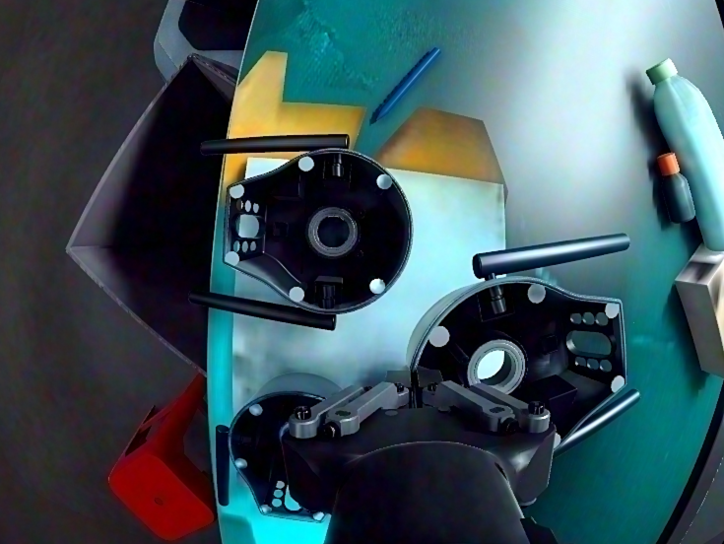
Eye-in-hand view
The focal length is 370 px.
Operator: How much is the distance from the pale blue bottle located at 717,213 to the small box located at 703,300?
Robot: About 11 cm
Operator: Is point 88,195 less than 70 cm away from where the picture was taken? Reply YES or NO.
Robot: NO
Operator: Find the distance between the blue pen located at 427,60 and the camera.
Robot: About 32 cm
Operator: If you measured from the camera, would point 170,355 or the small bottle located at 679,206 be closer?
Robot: The small bottle located at 679,206
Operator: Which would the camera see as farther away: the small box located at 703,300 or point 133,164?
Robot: Point 133,164
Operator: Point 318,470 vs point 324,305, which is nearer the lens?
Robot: Point 318,470
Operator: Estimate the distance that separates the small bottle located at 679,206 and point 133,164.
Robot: About 80 cm
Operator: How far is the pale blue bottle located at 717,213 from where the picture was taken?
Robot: About 31 cm
